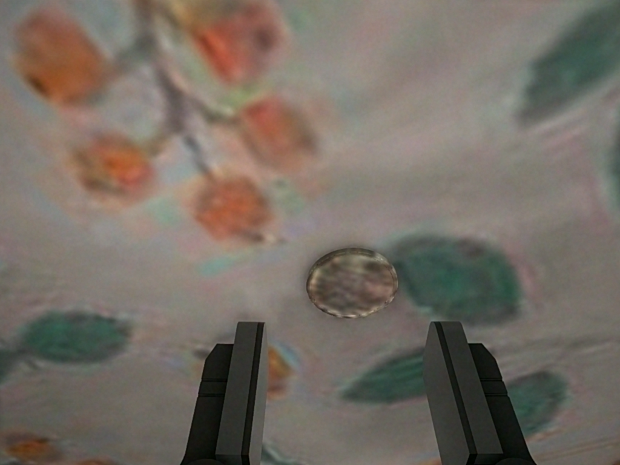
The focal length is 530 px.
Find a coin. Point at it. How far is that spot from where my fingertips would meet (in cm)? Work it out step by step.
Where the fingertips would meet: pixel (347, 358), depth ≈ 13.6 cm
Coin: pixel (339, 271), depth ≈ 14.2 cm
Ahead = object depth − fingertip depth = 14.2 − 13.6 = 0.6 cm
Right of the fingertips ≈ -0.2 cm
Down from the fingertips ≈ -2.2 cm
Total distance = √(ahead² + right² + down²) = √(0.6² + (-0.2)² + (-2.2)²) = 2.3 cm
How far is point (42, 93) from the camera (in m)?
0.114
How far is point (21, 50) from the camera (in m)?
0.109
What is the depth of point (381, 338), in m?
0.162
